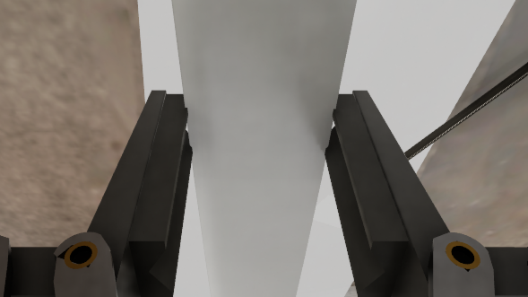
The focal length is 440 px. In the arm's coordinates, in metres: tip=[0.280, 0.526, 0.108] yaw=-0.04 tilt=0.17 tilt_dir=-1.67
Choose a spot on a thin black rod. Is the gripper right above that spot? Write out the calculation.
Thin black rod: at (473, 107)
Where the gripper would land: (257, 81)
Gap right in the picture ≈ 0.079 m
Gap up in the picture ≈ -0.009 m
Picture right, in the arm's axes = (cos(yaw), sin(yaw)) = (cos(-0.04), sin(-0.04)) = (0.999, -0.040)
Picture up, in the arm's axes = (-sin(yaw), cos(yaw)) = (0.040, 0.999)
Move = gap right × picture right + gap up × picture up = 0.079 × (0.999, -0.040) + (-0.009) × (0.040, 0.999) = (0.079, -0.012) m
Goal = tip + move = (0.280, 0.526) + (0.079, -0.012) = (0.359, 0.514) m
Length of the move = √(0.079² + (-0.012)²) = 0.080 m
Lined up (within 0.02 m)? 0.080 ≥ 0.02, so no
